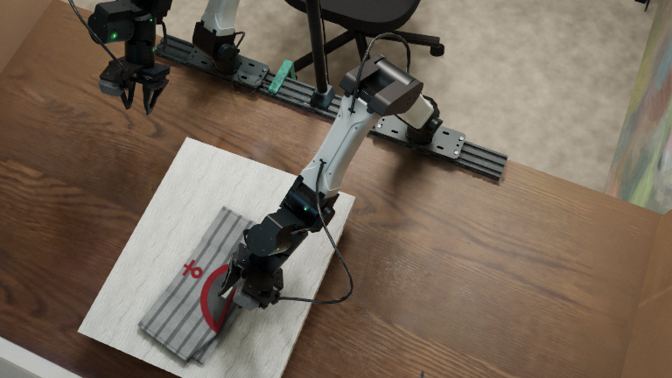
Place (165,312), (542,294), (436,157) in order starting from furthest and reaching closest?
(436,157), (542,294), (165,312)

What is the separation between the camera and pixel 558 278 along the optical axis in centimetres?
128.1

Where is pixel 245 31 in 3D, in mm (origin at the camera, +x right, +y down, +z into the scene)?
(-372, -648, 2496)

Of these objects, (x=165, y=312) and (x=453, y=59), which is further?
(x=453, y=59)

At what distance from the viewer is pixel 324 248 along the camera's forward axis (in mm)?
1236

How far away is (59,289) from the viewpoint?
1.315 meters

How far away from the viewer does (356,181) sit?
54.73 inches

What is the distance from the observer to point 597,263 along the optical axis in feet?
4.234

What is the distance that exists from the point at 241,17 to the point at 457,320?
1730mm

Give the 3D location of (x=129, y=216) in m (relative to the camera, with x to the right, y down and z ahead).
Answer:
(-0.467, 0.062, 1.377)

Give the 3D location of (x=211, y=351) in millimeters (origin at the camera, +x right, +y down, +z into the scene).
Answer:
(-237, 308, 1155)

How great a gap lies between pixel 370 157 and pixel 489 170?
0.271 m

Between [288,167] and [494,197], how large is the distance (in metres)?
0.474

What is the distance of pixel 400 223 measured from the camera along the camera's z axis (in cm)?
134.5

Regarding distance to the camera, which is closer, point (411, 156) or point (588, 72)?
point (411, 156)

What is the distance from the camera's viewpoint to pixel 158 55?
154.4 cm

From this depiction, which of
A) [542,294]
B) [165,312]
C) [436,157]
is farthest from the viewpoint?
[436,157]

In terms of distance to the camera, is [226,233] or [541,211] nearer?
[226,233]

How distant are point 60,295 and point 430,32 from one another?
1.732 metres

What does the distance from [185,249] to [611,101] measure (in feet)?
5.800

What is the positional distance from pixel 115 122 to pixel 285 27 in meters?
1.179

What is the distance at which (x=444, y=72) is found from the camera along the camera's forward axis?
2377 millimetres

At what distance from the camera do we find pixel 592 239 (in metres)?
1.313
